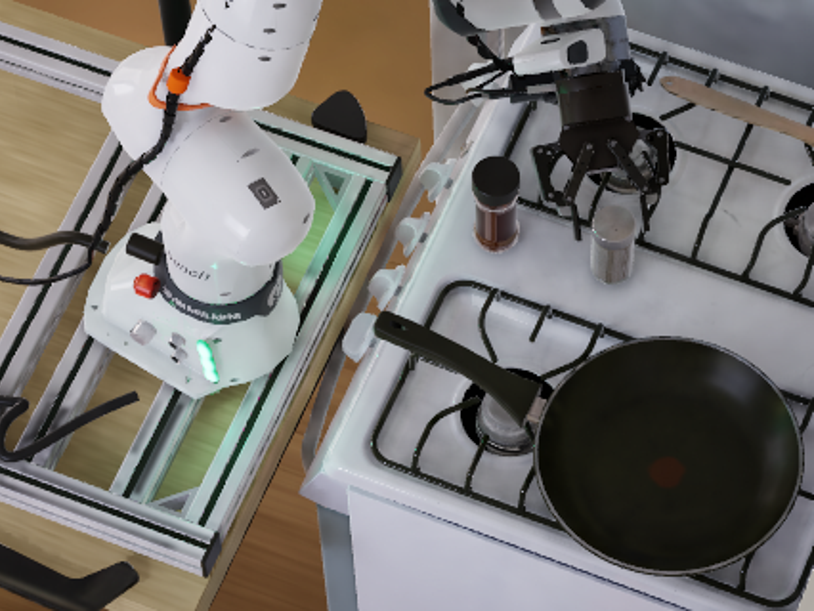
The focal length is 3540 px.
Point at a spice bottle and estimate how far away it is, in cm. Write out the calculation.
Location: (612, 262)
Edge pixels: (590, 261), (633, 261)
Size in pixels = 633 - 590 = 43 px
True size ~ 4.4 cm
Depth = focal length * true size / size in pixels = 3540 * 4.4 / 43 = 362.2 cm
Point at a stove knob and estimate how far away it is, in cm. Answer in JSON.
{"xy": [388, 281], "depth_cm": 373.0}
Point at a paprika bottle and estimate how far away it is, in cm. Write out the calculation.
Location: (490, 222)
Edge pixels: (473, 223), (517, 223)
Size in pixels = 517 - 473 = 44 px
True size ~ 4.5 cm
Depth = focal length * true size / size in pixels = 3540 * 4.5 / 44 = 362.0 cm
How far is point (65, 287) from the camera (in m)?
3.716
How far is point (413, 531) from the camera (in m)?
3.624
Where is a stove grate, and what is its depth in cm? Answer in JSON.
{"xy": [442, 484], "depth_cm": 356.6}
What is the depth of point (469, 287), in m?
3.688
